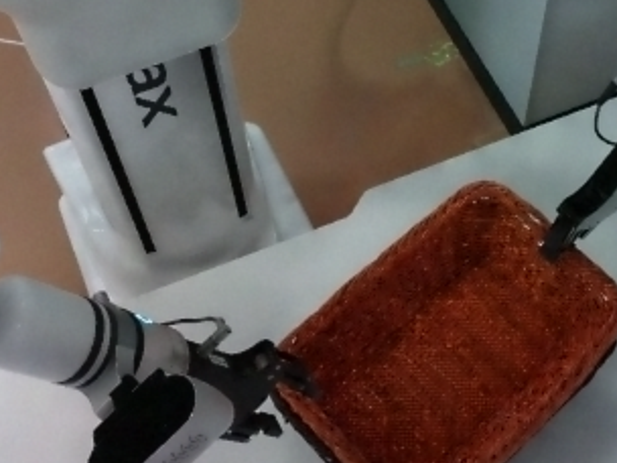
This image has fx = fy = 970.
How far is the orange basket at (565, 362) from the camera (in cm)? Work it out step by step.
Physical size ≈ 21.3 cm
Opposite edges: (373, 260), (535, 433)
Apparent size = √((535 - 373)² + (433 - 260)²) = 237 px
Depth = focal length · physical size / apparent size = 970 · 21.3 / 237 = 87.2 cm
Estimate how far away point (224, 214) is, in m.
1.469
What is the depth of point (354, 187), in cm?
202.1
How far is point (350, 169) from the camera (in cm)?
204.7
